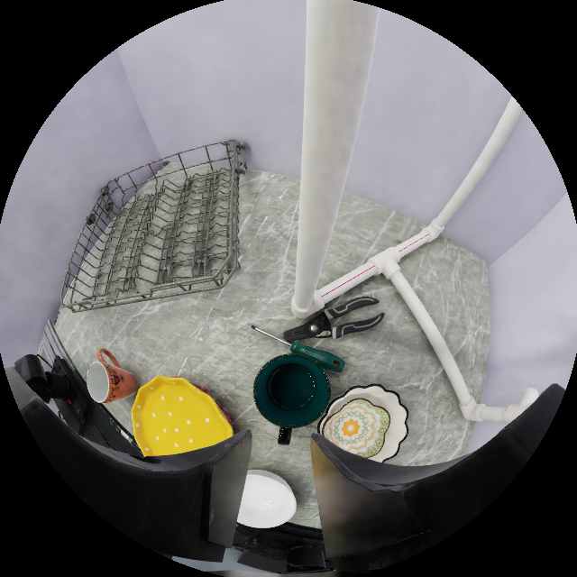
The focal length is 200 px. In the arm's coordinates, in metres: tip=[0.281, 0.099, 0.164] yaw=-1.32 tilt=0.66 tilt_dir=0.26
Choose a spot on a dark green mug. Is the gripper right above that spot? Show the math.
Dark green mug: pixel (306, 383)
Spot straight below the gripper: (286, 394)
Offset right in the picture: about 0.031 m
Offset up in the picture: about 0.018 m
Picture right, in the arm's axes = (cos(yaw), sin(yaw)) = (cos(-1.32), sin(-1.32)) = (0.248, -0.969)
Picture up, in the arm's axes = (-sin(yaw), cos(yaw)) = (0.969, 0.248)
Move = offset right * picture right + offset up * picture up = 0.031 * (0.248, -0.969) + 0.018 * (0.969, 0.248) = (0.025, -0.026) m
Target = tip + move = (0.281, 0.099) + (0.025, -0.026) = (0.306, 0.073) m
Distance to move = sqrt(0.025^2 + (-0.026)^2) = 0.036 m
Lined up (within 0.02 m)? 0.036 >= 0.02, so no
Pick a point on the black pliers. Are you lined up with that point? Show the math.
Black pliers: pixel (319, 326)
Spot straight below the gripper: (286, 394)
Offset right in the picture: about 0.053 m
Offset up in the picture: about 0.107 m
Picture right, in the arm's axes = (cos(yaw), sin(yaw)) = (cos(-1.32), sin(-1.32)) = (0.248, -0.969)
Picture up, in the arm's axes = (-sin(yaw), cos(yaw)) = (0.969, 0.248)
Move = offset right * picture right + offset up * picture up = 0.053 * (0.248, -0.969) + 0.107 * (0.969, 0.248) = (0.117, -0.025) m
Target = tip + move = (0.281, 0.099) + (0.117, -0.025) = (0.398, 0.074) m
Distance to move = sqrt(0.117^2 + (-0.025)^2) = 0.120 m
Lined up (within 0.02 m)? 0.120 >= 0.02, so no
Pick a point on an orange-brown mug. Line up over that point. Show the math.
Orange-brown mug: pixel (110, 380)
Spot straight below the gripper: (286, 394)
Offset right in the picture: about -0.271 m
Offset up in the picture: about -0.012 m (measured in the arm's xy plane; from this camera angle, the point appears above the landing spot)
Picture right, in the arm's axes = (cos(yaw), sin(yaw)) = (cos(-1.32), sin(-1.32)) = (0.248, -0.969)
Picture up, in the arm's axes = (-sin(yaw), cos(yaw)) = (0.969, 0.248)
Move = offset right * picture right + offset up * picture up = -0.271 * (0.248, -0.969) + (-0.012) * (0.969, 0.248) = (-0.079, 0.260) m
Target = tip + move = (0.281, 0.099) + (-0.079, 0.260) = (0.202, 0.359) m
Distance to move = sqrt((-0.079)^2 + 0.260^2) = 0.272 m
Lined up already (within 0.02 m)? 0.272 >= 0.02, so no
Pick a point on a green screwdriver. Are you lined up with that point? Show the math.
Green screwdriver: pixel (329, 361)
Spot straight below the gripper: (286, 394)
Offset right in the picture: about 0.063 m
Offset up in the picture: about 0.050 m
Picture right, in the arm's axes = (cos(yaw), sin(yaw)) = (cos(-1.32), sin(-1.32)) = (0.248, -0.969)
Picture up, in the arm's axes = (-sin(yaw), cos(yaw)) = (0.969, 0.248)
Move = offset right * picture right + offset up * picture up = 0.063 * (0.248, -0.969) + 0.050 * (0.969, 0.248) = (0.064, -0.049) m
Target = tip + move = (0.281, 0.099) + (0.064, -0.049) = (0.345, 0.050) m
Distance to move = sqrt(0.064^2 + (-0.049)^2) = 0.081 m
Lined up (within 0.02 m)? 0.081 >= 0.02, so no
